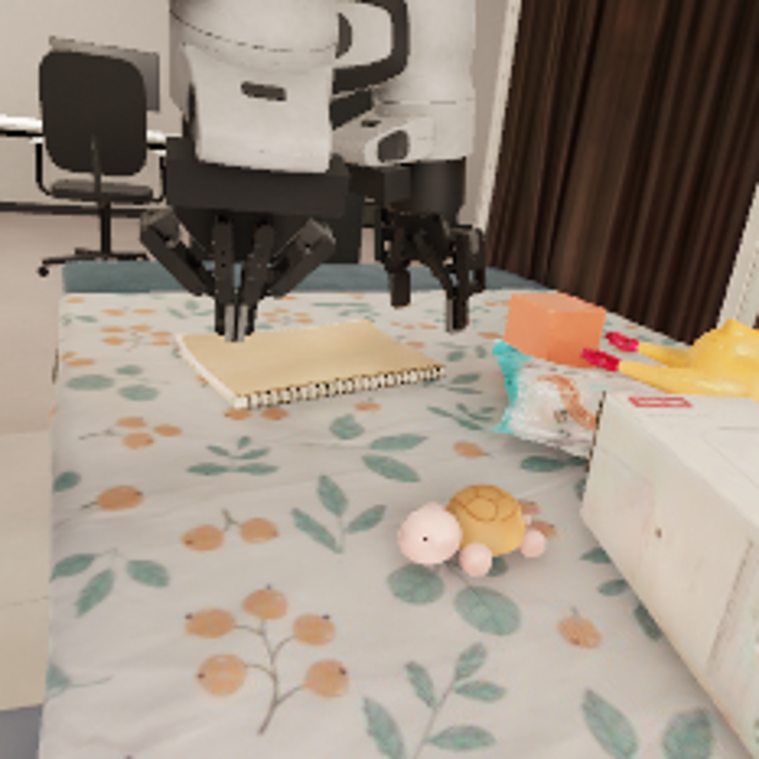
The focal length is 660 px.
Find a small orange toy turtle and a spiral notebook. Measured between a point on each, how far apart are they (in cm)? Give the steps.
Small orange toy turtle: pixel (496, 529), depth ≈ 35.5 cm
Spiral notebook: pixel (363, 363), depth ≈ 60.3 cm
Gap in the image plane ≈ 12.9 cm
Depth gap = 60.3 − 35.5 = 24.8 cm
Straight-line distance = √(gap in the image plane² + depth gap²) = √(12.9² + 24.8²) = 28.0 cm
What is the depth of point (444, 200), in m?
0.587
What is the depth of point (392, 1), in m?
0.494
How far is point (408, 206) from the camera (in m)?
0.588
